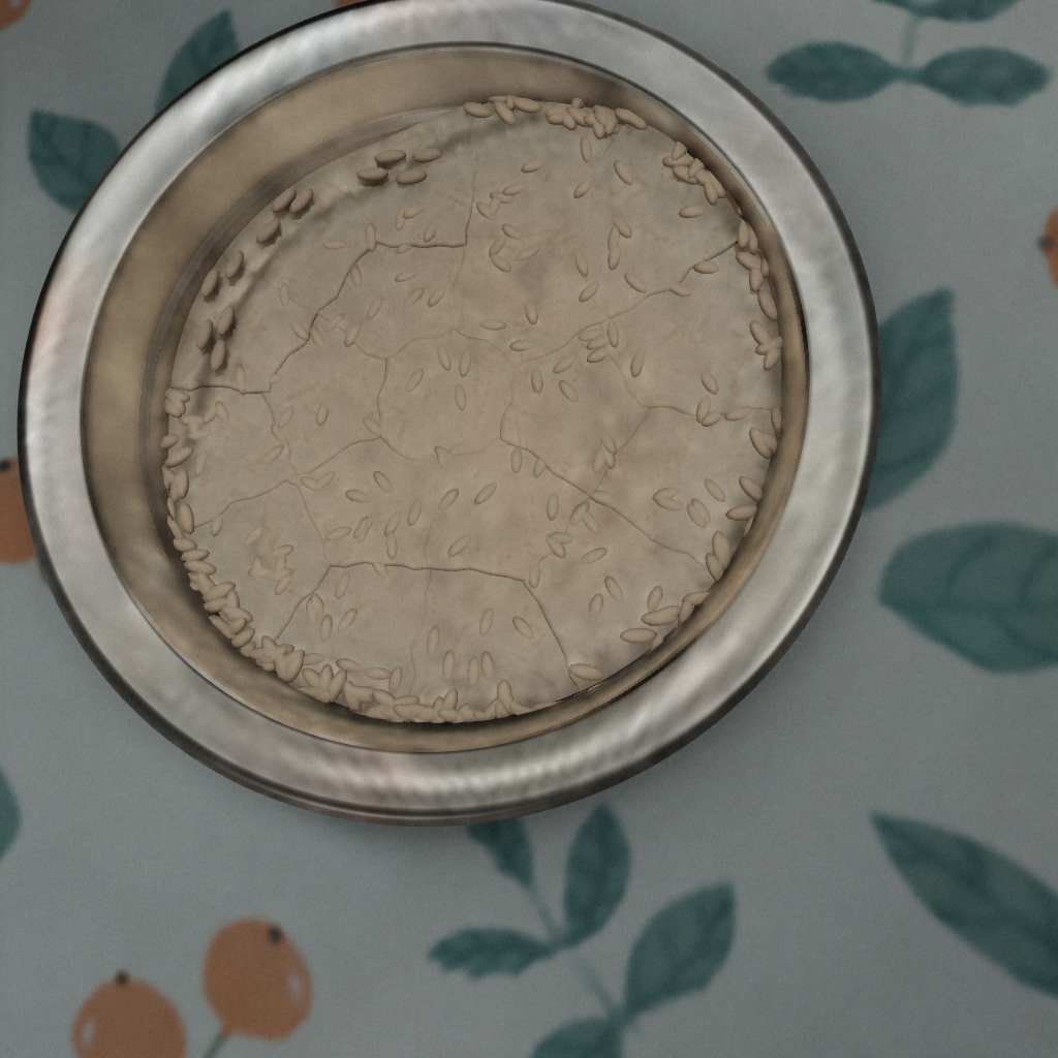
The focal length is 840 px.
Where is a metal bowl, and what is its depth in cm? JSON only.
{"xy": [97, 407], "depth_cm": 14.0}
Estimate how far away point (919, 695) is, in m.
0.152
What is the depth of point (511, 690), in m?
0.131
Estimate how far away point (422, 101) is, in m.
0.151
